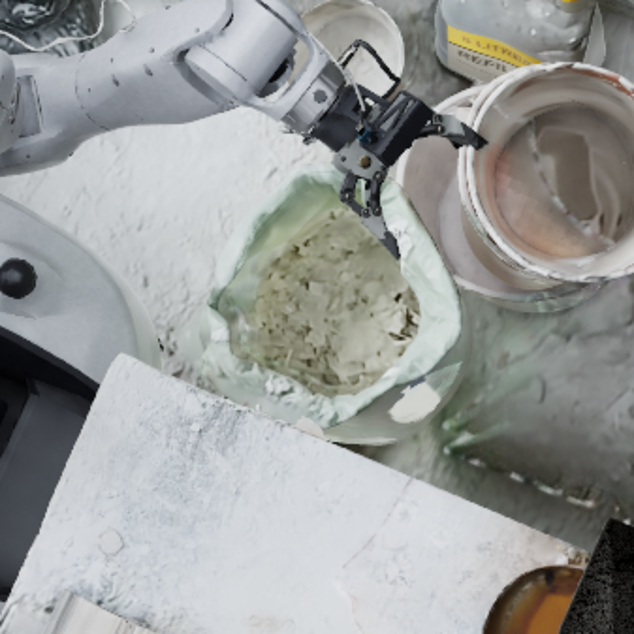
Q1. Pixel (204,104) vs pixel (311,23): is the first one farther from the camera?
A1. No

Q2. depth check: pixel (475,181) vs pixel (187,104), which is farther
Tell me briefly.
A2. Ranking pixel (475,181) and pixel (187,104) by depth, the farther comes out as pixel (475,181).

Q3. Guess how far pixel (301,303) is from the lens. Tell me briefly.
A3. Along the camera's viewing axis, pixel (301,303) is 4.25 meters out.

